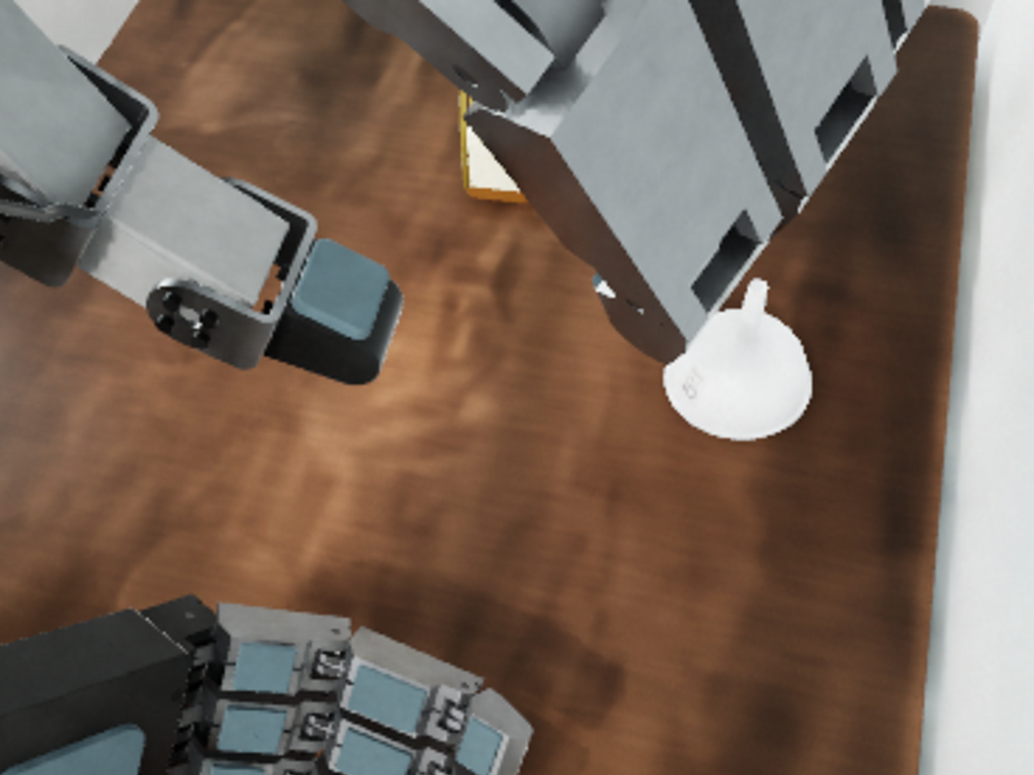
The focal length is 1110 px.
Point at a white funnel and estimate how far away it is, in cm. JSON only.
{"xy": [745, 372], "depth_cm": 60.4}
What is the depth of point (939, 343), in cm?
65.1
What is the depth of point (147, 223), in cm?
23.2
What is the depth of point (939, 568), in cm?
61.6
